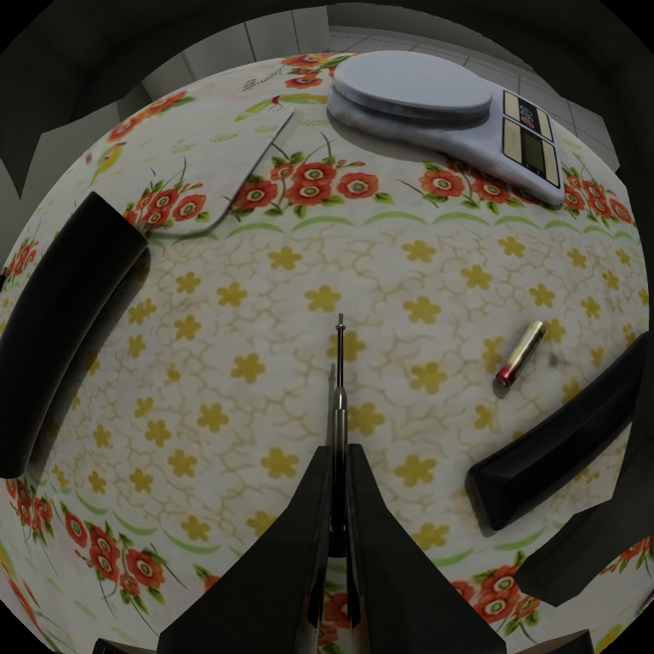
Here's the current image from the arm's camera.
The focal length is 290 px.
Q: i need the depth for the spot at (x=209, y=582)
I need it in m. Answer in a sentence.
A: I'd estimate 0.111 meters.
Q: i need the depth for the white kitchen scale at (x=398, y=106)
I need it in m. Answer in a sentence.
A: I'd estimate 0.161 meters.
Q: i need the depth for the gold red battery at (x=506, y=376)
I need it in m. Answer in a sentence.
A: I'd estimate 0.124 meters.
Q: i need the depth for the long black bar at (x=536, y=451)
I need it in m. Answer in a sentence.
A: I'd estimate 0.106 meters.
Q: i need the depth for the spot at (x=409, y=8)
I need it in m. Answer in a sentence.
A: I'd estimate 0.008 meters.
